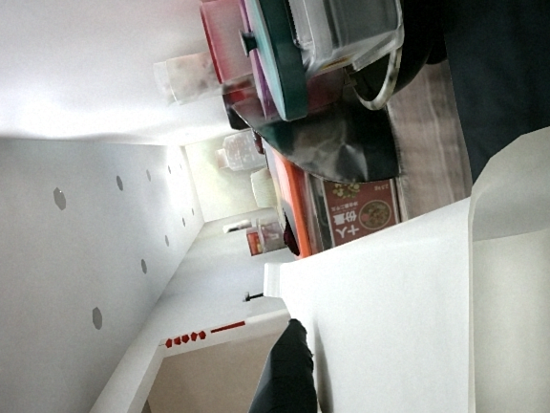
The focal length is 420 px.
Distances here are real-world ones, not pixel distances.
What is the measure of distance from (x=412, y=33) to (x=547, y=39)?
267 mm

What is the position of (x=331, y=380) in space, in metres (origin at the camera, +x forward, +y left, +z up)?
(0.078, -0.011, -0.032)

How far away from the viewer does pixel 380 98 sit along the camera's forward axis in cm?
86.8

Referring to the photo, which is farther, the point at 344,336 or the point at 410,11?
the point at 410,11

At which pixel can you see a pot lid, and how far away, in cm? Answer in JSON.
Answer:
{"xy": [286, 87], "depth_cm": 77.3}

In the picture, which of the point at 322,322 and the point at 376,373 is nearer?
the point at 376,373

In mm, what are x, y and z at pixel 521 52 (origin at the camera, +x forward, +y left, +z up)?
(575, -341, 213)

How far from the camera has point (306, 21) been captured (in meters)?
0.693

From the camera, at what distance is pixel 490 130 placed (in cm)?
69.2

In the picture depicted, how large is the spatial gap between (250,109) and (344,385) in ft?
3.868

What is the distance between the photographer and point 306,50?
74.5cm

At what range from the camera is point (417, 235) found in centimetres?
3.2

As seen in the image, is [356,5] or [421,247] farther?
[356,5]

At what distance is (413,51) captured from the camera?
781 mm

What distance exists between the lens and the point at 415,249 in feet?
0.106

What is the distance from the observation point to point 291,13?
2.282ft

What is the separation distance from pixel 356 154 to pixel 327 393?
110.0cm
